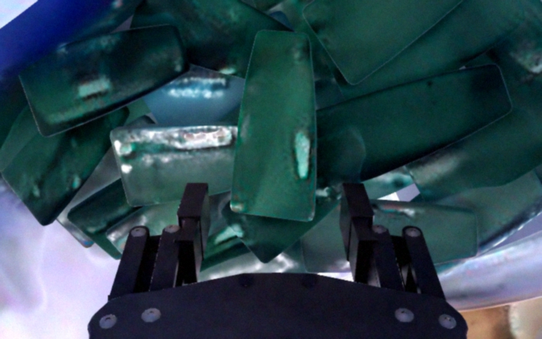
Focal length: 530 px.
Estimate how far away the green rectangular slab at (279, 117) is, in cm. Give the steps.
Real size ~ 7.8 cm
Endpoints: (271, 216), (287, 31)
Size in pixels = sqrt((287 - 271)**2 + (216 - 31)**2) = 186 px
Distance = focal length * real size / size in pixels = 530 * 7.8 / 186 = 22.2 cm
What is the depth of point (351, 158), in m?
0.233
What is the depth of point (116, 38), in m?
0.229
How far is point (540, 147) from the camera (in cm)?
22.4
